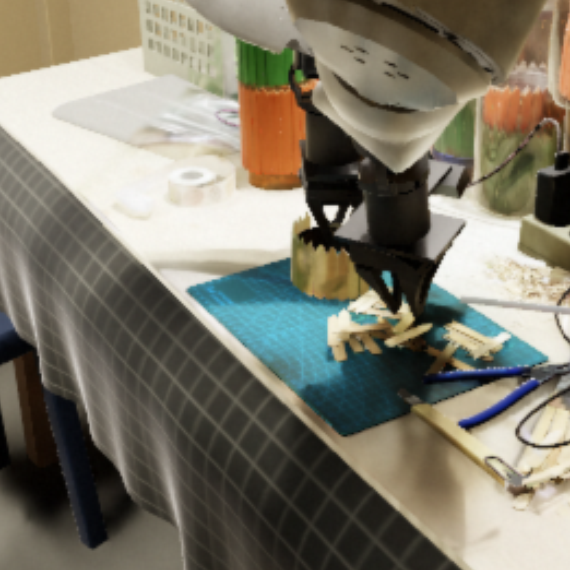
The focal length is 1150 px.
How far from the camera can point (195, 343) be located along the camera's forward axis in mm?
1148

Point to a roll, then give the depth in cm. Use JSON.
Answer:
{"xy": [182, 191], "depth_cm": 138.6}

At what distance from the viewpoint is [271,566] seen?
3.294 feet

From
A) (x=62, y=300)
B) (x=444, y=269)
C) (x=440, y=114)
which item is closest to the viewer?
(x=440, y=114)

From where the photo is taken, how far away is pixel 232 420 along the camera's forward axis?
1.065 metres

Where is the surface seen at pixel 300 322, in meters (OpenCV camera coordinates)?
(0.015, 0.037, 1.139)

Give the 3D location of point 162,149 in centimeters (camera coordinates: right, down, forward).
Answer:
(-16.5, -18.3, 153.9)

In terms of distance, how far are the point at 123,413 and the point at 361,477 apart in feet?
1.311

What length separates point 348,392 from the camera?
1.030m

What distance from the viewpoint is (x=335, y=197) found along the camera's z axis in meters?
1.175

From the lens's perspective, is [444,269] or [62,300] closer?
[444,269]

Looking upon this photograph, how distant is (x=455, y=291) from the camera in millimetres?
1193

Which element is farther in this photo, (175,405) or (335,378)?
(175,405)

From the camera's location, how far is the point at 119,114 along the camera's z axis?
1.629 metres

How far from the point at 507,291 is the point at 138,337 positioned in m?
0.387

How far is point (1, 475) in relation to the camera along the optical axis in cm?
209.7

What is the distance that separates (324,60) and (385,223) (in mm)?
420
